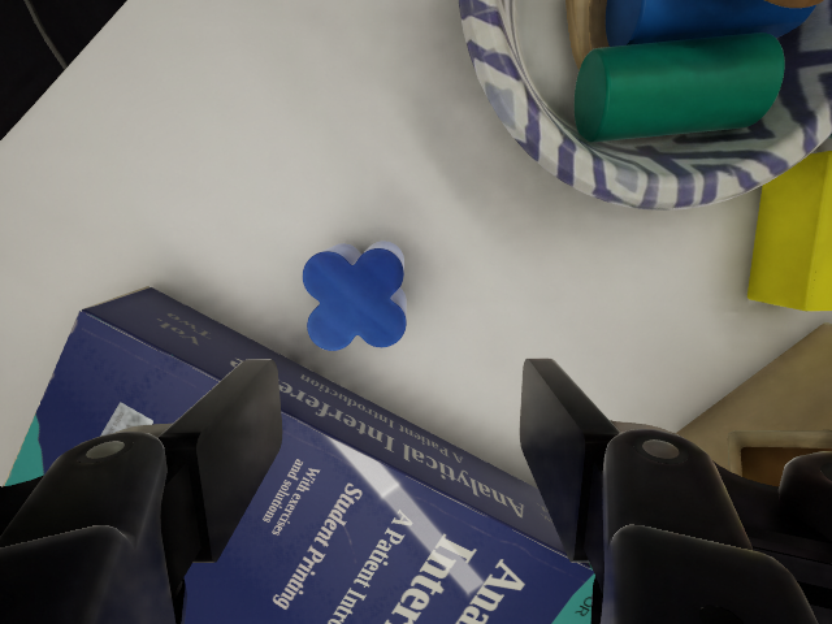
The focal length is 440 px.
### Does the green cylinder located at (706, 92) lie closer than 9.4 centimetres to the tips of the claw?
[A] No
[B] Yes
A

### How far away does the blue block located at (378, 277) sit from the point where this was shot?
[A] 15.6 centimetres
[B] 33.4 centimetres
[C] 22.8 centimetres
A

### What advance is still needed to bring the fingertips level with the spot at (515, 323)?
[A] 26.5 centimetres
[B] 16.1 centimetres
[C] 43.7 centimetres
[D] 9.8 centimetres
D

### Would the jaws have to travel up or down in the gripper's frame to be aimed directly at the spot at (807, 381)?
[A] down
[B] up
A

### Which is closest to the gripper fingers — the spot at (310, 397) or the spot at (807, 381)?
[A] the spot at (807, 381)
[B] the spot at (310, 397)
B

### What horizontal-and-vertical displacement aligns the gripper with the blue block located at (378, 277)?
Left by 0.9 centimetres; up by 1.8 centimetres.

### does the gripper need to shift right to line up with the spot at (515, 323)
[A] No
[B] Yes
B

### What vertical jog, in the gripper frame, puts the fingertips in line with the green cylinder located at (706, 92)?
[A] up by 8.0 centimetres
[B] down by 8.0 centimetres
A

